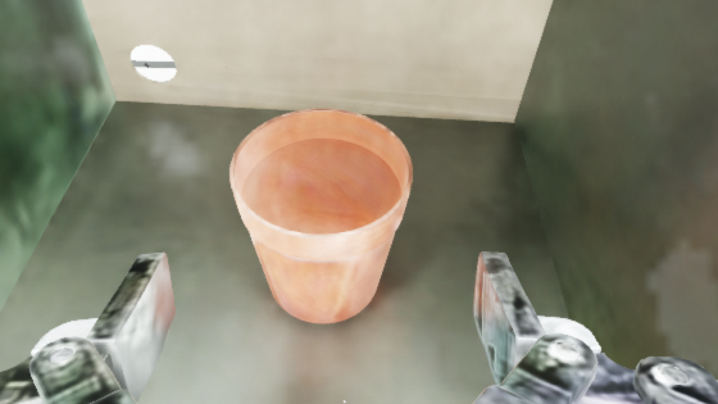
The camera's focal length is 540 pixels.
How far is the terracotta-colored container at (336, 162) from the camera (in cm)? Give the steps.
True size ~ 9.7 cm
Edge pixels: (294, 111), (371, 300)
Apparent size = sqrt((371 - 294)**2 + (300 - 111)**2) = 204 px
Distance = focal length * true size / apparent size = 540 * 9.7 / 204 = 25.7 cm
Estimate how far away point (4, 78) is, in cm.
26.0
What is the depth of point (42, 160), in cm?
29.5
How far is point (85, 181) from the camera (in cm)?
32.9
